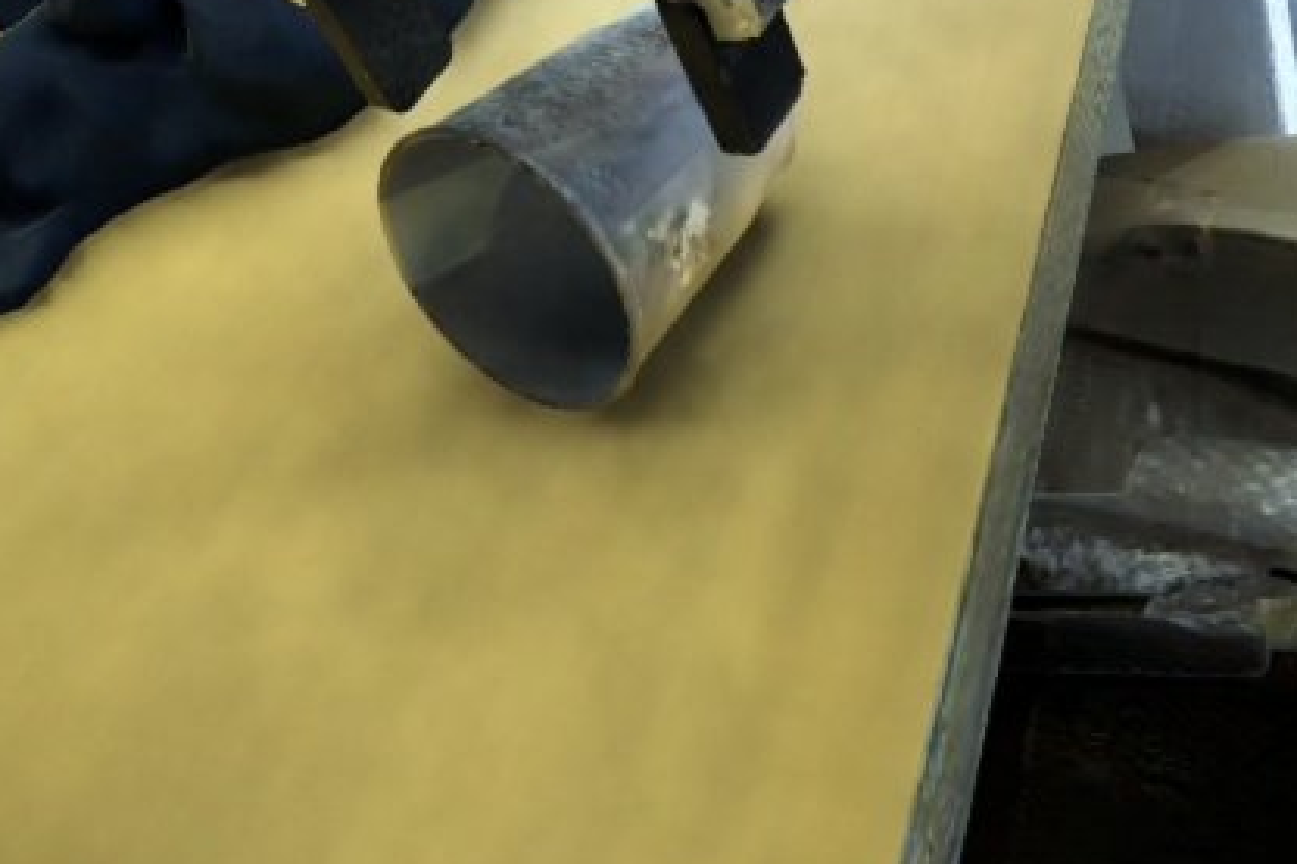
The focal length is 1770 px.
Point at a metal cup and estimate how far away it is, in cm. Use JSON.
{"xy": [553, 201], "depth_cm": 38.7}
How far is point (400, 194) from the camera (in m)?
0.356
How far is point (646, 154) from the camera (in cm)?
33.3
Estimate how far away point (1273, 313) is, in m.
0.799
